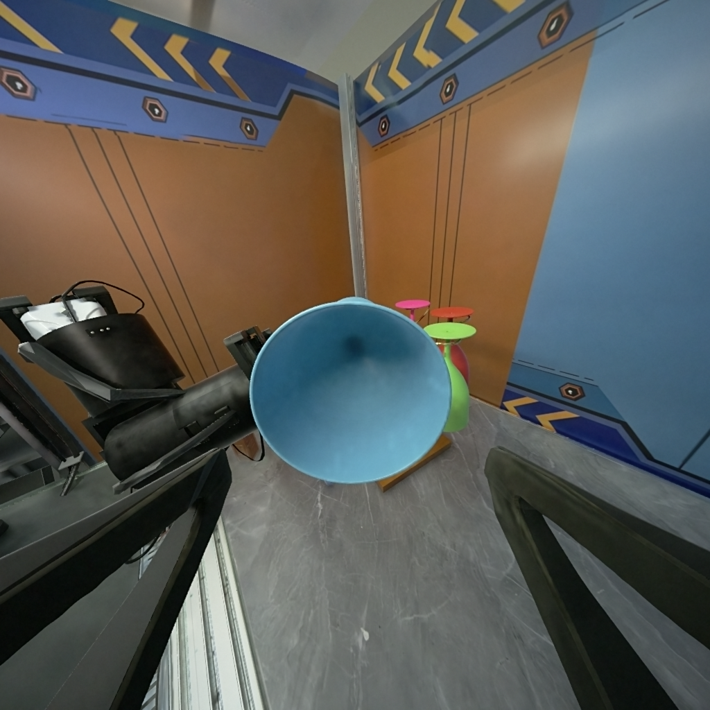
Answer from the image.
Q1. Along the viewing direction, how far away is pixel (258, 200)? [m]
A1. 0.660 meters.

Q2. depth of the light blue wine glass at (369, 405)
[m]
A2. 0.156 meters.

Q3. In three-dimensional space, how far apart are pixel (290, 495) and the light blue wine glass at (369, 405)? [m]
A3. 0.449 meters.

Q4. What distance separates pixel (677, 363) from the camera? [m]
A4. 0.404 meters.

